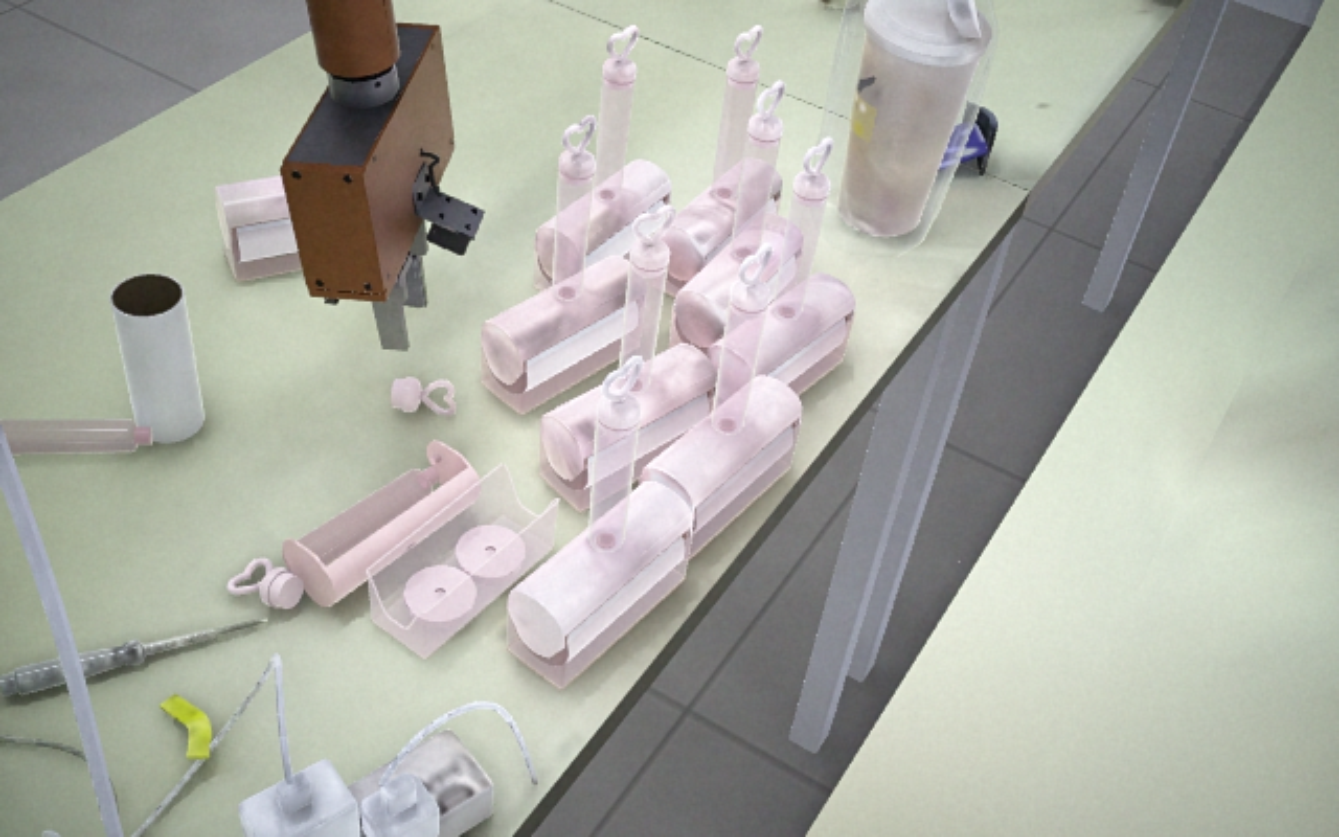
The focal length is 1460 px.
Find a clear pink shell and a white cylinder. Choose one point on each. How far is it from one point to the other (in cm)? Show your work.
Clear pink shell: pixel (427, 628), depth ≈ 78.0 cm
White cylinder: pixel (151, 381), depth ≈ 86.2 cm
Difference in the image plane ≈ 22.2 cm
Depth difference = 86.2 - 78.0 = 8.2 cm
Straight-line distance = sqrt(difference in the image plane^2 + depth difference^2) = sqrt(22.2^2 + 8.2^2) = 23.7 cm
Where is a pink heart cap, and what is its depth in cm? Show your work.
Location: (404, 390)
Edge pixels: (391, 393), (453, 397)
Span in the image = sqrt((453 - 391)^2 + (397 - 393)^2) = 62 px
True span ≈ 3.9 cm
Distance from the camera = focal length * true span / span in the image = 1460 * 3.9 / 62 = 91.8 cm
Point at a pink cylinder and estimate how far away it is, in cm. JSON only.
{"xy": [808, 350], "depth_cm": 95.7}
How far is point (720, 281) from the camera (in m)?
0.970
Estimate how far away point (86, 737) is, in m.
0.381
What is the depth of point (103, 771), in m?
0.393
